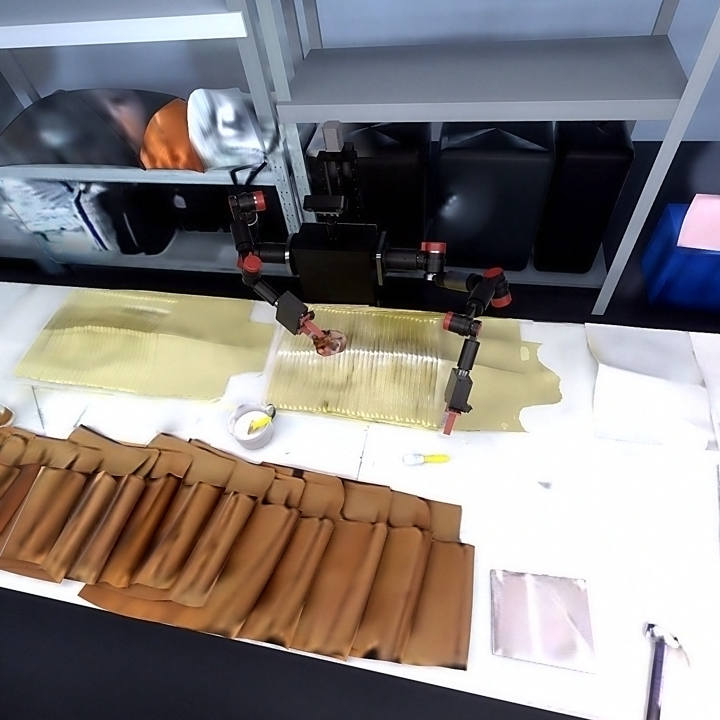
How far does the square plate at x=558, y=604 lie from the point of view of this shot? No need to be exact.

1.2 m

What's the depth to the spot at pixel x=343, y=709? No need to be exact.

1.7 m

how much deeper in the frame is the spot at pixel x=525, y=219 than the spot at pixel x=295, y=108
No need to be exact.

0.4 m

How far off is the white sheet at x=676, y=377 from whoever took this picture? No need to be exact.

1.6 m

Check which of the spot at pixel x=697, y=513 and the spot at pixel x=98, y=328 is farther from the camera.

the spot at pixel x=98, y=328

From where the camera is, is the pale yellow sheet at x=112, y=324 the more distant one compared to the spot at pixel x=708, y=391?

yep

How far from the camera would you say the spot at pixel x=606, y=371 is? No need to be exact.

1.5 m

